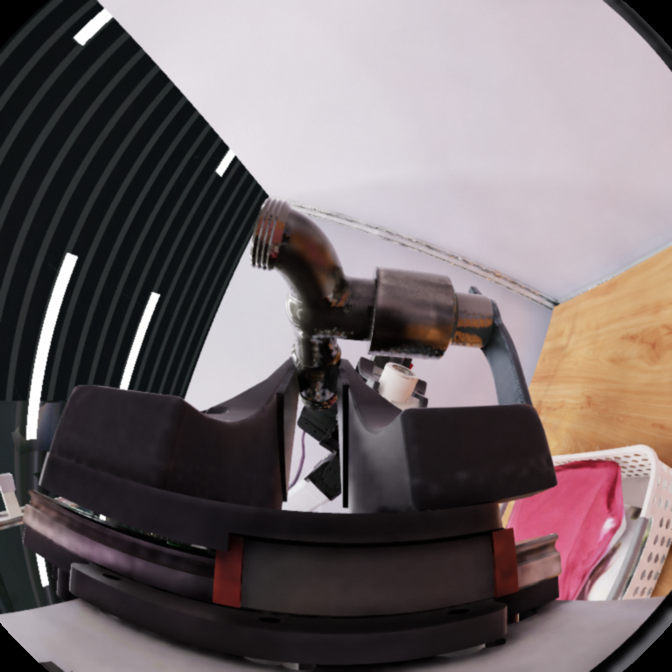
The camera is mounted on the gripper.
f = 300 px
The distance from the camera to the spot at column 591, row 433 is 33 cm.
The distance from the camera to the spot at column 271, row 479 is 9 cm.
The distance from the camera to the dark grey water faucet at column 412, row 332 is 9 cm.
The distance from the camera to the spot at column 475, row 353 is 76 cm.
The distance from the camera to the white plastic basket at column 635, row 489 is 19 cm.
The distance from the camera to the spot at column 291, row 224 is 7 cm.
